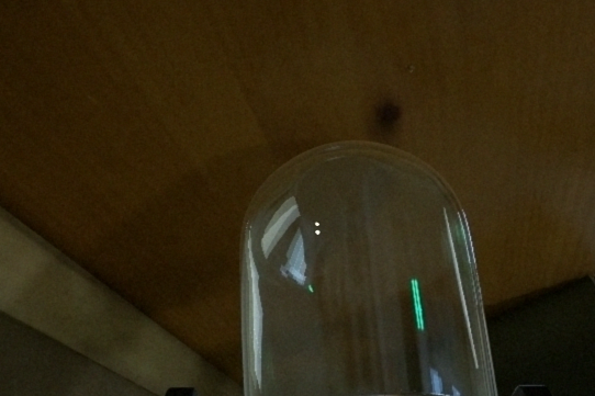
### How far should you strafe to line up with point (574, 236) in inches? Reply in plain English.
5.5 in to the right to line up with point (574, 236).

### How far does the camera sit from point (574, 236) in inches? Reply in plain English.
Point (574, 236) sits about 8.0 in away.

